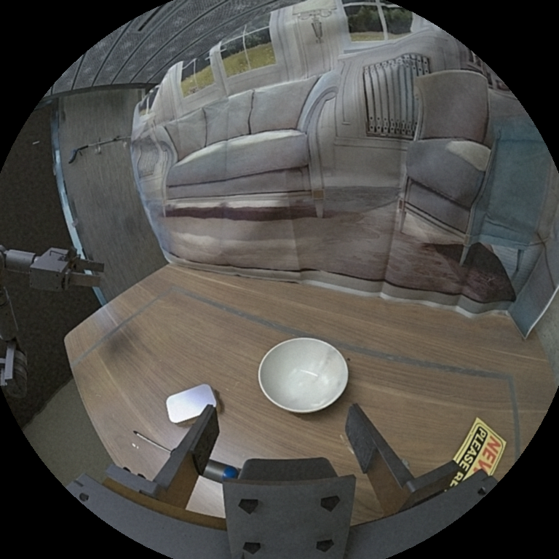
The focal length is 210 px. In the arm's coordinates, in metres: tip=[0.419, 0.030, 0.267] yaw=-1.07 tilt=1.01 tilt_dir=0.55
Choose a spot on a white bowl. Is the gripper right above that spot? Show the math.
White bowl: pixel (294, 361)
Where the gripper would land: (291, 461)
Error right in the image ≈ 0.011 m
Error up in the image ≈ 0.181 m
Image right, in the arm's axes = (cos(yaw), sin(yaw)) = (cos(-1.07), sin(-1.07)) = (0.480, -0.877)
Image up, in the arm's axes = (-sin(yaw), cos(yaw)) = (0.877, 0.480)
Move = error right × image right + error up × image up = 0.011 × (0.480, -0.877) + 0.181 × (0.877, 0.480) = (0.164, 0.077) m
Goal = tip + move = (0.419, 0.030) + (0.164, 0.077) = (0.583, 0.107) m
Distance to move = √(0.164² + 0.077²) = 0.181 m
Lined up (within 0.02 m)? 0.181 ≥ 0.02, so no
